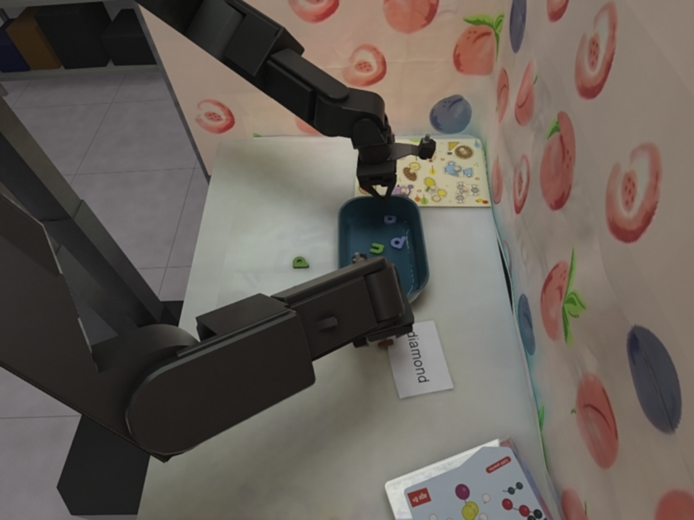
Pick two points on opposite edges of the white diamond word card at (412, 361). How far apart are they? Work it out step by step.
True size ~ 9.2 cm
Edges: (391, 368), (443, 352)
Apparent size = sqrt((443 - 391)**2 + (368 - 352)**2) = 54 px
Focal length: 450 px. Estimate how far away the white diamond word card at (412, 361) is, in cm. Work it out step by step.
Depth = focal length * true size / apparent size = 450 * 9.2 / 54 = 76.7 cm
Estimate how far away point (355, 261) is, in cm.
71.5
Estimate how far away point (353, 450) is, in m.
0.677
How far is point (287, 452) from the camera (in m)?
0.681
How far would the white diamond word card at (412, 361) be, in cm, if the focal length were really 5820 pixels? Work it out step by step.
Depth = focal length * true size / apparent size = 5820 * 9.2 / 54 = 991.6 cm
